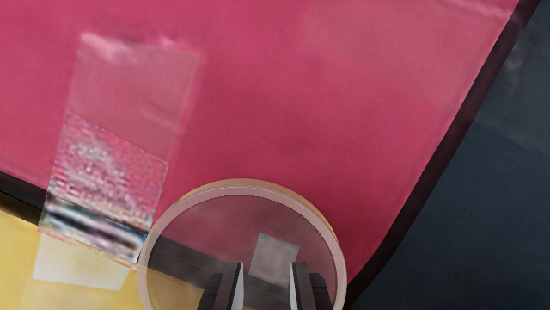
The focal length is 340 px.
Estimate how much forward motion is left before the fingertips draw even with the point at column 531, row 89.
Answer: Around 2.2 centimeters to go.
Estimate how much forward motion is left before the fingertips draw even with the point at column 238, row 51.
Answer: Around 2.0 centimeters to go.
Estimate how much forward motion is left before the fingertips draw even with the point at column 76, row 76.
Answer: Around 2.1 centimeters to go.
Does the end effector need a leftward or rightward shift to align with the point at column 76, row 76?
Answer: Pretty sure it's left.
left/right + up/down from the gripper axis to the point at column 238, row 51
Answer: The in-plane displacement from the gripper axis to the point at column 238, row 51 amounts to 1.2 centimeters to the left and 10.2 centimeters up.
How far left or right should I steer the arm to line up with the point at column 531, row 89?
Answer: Should be 11.9 centimeters to the right.
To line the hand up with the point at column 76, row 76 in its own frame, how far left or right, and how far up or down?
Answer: Move 8.4 centimeters to the left and 9.1 centimeters up.
